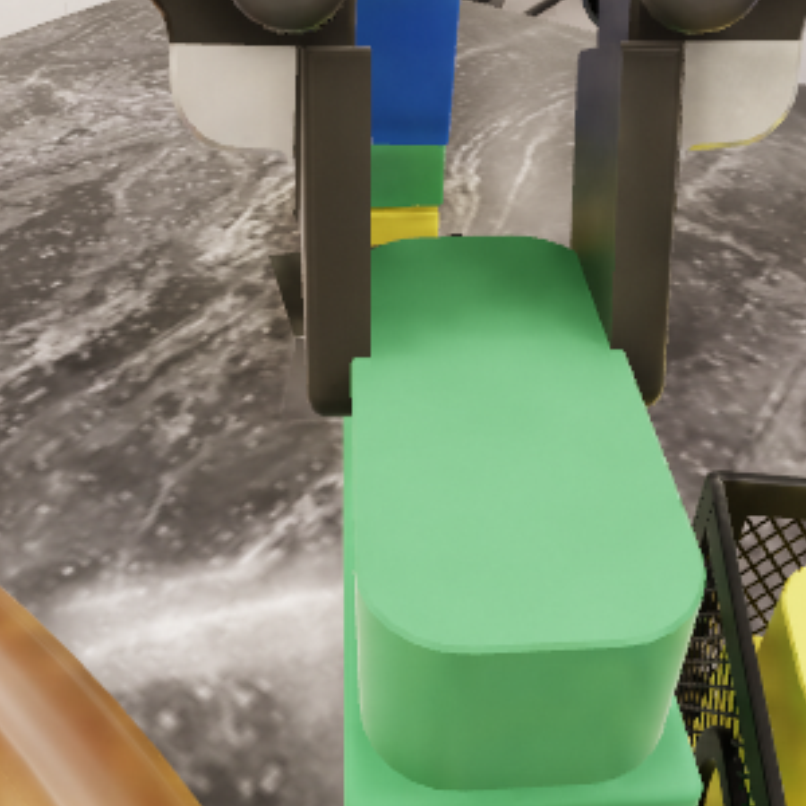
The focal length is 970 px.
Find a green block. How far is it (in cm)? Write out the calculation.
Position in the image: (557, 613)
Endpoints: (343, 573), (706, 573)
Apparent size = 706 - 343 = 363 px
Real size ≈ 2.9 cm
Depth = focal length * real size / apparent size = 970 * 2.9 / 363 = 7.7 cm
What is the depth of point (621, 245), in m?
0.098
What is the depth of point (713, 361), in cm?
26.6
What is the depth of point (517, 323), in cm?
10.4
